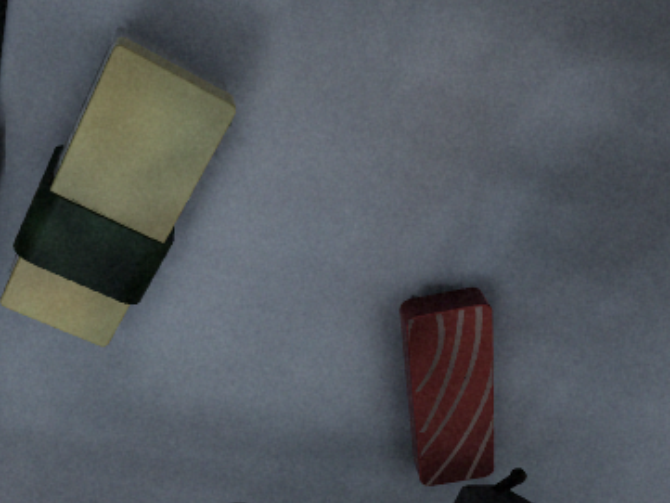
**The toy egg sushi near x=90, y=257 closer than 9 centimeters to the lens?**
nope

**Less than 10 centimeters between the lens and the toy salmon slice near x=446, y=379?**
nope

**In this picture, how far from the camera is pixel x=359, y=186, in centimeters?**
22.6 centimeters

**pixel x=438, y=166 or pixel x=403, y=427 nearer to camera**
pixel x=438, y=166

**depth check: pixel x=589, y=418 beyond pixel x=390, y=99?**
yep

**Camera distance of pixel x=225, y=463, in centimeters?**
27.0 centimeters

